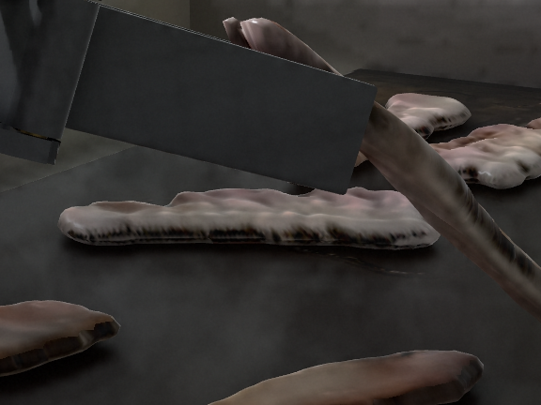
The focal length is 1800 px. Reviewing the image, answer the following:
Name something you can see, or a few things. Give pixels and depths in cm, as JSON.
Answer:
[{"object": "bacon strip", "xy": [505, 262], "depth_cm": 42.3}]

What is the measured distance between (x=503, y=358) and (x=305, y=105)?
7.18 inches

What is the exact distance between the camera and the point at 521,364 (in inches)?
20.08

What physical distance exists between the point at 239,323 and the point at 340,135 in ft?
0.63

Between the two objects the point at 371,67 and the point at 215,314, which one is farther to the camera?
the point at 371,67

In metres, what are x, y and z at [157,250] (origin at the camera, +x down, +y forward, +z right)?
(0.017, 0.618, -0.039)

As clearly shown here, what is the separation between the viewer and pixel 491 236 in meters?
0.41

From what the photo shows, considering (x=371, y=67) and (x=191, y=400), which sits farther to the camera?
(x=371, y=67)

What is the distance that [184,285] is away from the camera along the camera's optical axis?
0.58 metres

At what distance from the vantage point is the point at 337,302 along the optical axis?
1.849 ft

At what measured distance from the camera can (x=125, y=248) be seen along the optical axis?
0.62 metres

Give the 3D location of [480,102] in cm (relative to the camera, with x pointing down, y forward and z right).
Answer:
(-4.7, 84.4, 9.8)

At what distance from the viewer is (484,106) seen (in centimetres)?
83.7

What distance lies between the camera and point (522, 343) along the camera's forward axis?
0.53m

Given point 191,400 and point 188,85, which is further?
point 191,400

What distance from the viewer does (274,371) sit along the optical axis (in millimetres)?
505
